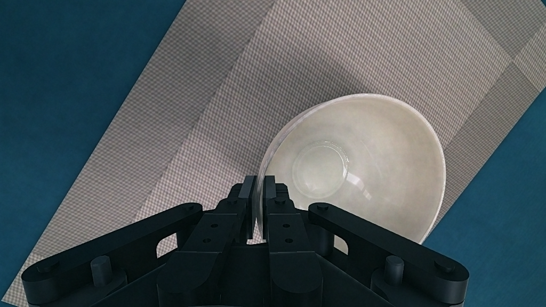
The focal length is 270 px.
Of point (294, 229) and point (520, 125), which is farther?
point (520, 125)

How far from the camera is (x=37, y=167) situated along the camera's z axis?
0.20 meters

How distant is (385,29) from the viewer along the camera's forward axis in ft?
0.71

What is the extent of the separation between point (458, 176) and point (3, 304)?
16.09 inches

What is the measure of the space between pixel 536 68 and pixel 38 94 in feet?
1.35

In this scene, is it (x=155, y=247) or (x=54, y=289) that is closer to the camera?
(x=54, y=289)

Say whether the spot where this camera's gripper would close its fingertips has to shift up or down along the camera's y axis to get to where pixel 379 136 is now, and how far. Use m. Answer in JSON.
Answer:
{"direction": "up", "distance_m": 0.037}

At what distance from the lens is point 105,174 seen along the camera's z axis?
20.2cm

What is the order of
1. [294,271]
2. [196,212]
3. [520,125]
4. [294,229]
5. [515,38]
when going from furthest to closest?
1. [520,125]
2. [515,38]
3. [196,212]
4. [294,229]
5. [294,271]

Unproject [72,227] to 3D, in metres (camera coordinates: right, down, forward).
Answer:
(-0.154, 0.057, 0.207)

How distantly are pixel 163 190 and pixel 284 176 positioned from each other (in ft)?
0.32

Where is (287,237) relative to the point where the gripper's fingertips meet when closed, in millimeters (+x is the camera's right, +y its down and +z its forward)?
(12, 1, -76)

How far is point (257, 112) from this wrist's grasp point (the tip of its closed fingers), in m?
0.08

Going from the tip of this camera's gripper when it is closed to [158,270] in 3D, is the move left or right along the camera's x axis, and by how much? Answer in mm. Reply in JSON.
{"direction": "left", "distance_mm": 25}

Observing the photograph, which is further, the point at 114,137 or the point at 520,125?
the point at 520,125

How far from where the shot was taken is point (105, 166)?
7.90 inches

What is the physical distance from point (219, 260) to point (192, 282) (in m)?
0.01

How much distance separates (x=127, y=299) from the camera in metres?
0.07

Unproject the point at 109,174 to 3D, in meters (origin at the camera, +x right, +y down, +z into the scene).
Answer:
(-0.123, 0.015, 0.203)

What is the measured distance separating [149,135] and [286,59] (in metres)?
0.12

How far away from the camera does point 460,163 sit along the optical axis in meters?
0.26

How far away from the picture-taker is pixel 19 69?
0.18m

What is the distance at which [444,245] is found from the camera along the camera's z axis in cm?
28.4

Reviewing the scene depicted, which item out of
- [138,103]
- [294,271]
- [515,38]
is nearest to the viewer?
[294,271]

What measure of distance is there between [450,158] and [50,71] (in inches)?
13.13

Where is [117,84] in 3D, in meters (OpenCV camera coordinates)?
(-0.111, -0.049, 0.192)

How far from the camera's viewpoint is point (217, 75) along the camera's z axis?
0.658 feet
